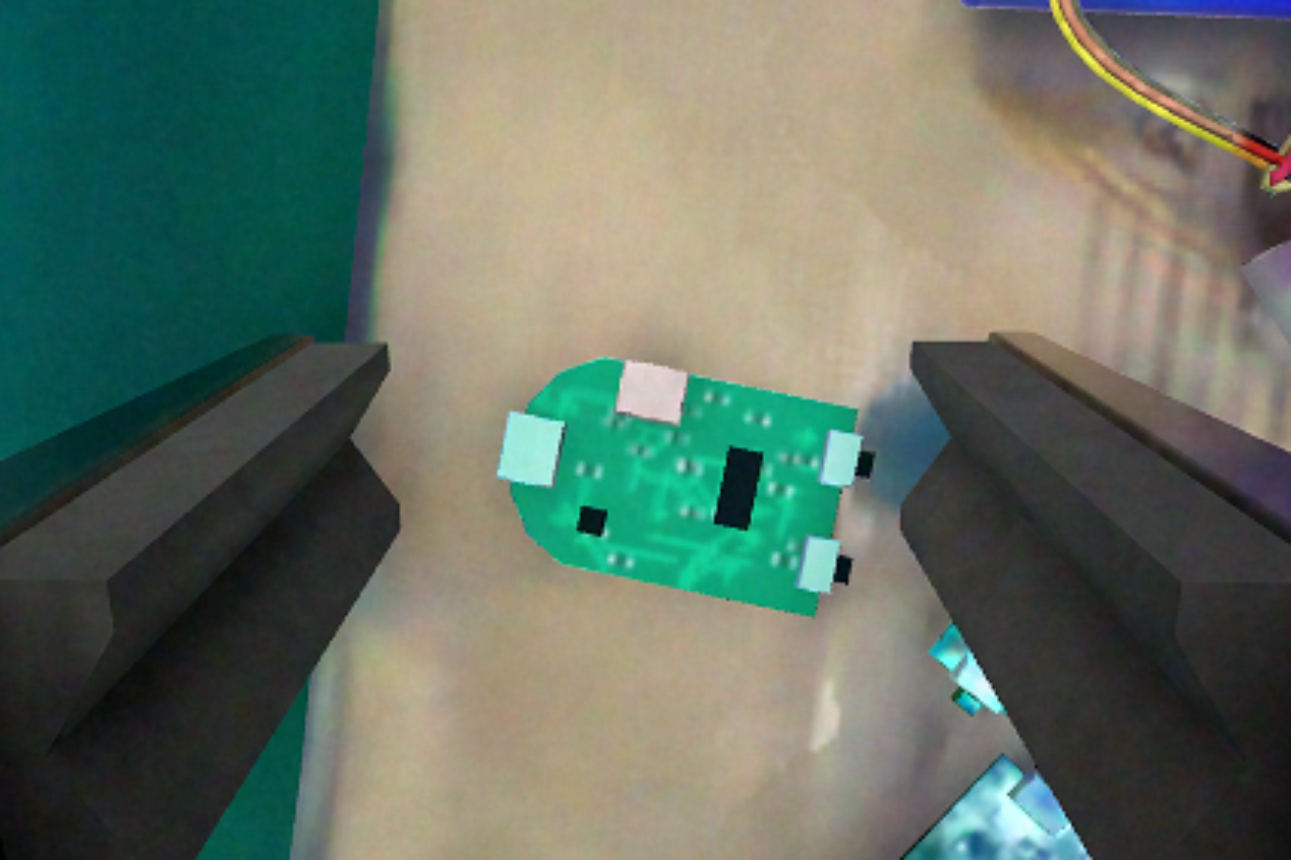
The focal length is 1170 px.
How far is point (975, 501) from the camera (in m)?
0.102
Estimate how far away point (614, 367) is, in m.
0.133
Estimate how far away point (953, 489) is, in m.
0.107
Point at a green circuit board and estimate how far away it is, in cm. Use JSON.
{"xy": [599, 440], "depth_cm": 13.3}
